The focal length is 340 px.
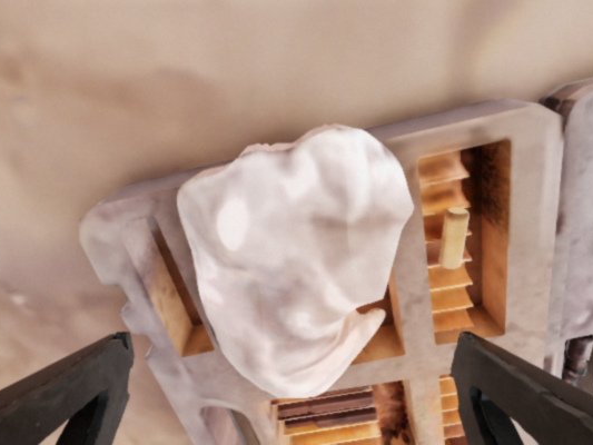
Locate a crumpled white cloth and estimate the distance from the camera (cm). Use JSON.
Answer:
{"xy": [308, 238], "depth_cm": 10.6}

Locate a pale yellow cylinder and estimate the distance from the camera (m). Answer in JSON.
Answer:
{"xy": [446, 260], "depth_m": 0.142}

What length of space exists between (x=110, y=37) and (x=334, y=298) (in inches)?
5.20

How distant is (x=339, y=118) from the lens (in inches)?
5.72

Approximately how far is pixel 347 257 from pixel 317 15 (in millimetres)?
94

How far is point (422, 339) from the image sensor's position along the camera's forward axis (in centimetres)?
16.1

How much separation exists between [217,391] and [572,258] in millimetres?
188

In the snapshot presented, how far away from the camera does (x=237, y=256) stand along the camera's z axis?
108 mm

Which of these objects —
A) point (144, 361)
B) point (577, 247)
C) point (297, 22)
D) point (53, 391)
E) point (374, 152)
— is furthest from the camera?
point (144, 361)

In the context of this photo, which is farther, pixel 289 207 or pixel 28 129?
pixel 28 129

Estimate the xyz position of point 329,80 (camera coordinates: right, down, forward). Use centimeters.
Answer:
(1.4, -5.9, 13.9)

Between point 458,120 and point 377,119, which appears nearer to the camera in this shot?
point 458,120

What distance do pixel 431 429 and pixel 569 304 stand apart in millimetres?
101

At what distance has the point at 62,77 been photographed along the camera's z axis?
0.458ft

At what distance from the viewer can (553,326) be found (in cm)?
16.7

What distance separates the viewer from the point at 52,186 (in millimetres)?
160

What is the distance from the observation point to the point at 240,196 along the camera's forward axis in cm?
10.2

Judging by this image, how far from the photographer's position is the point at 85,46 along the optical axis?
0.135m

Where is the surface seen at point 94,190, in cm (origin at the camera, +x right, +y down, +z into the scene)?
(-9.5, -1.5, 16.0)
